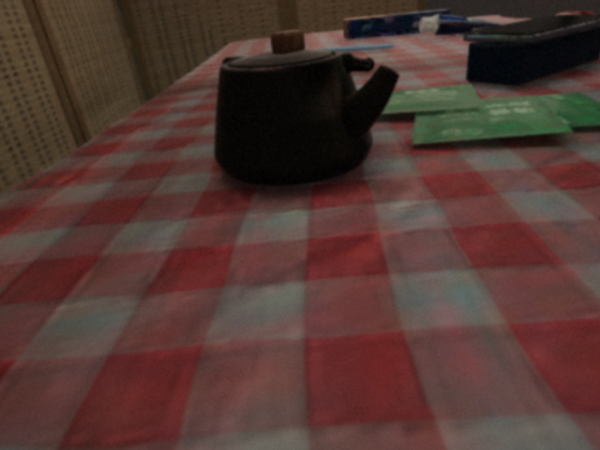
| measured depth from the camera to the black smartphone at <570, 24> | 38.1 cm |
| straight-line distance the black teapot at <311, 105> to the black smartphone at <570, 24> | 32.2 cm |
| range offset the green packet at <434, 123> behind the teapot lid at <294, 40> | 6.0 cm |
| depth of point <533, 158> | 23.4 cm |
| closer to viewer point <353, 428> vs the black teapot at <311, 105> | point <353, 428> |
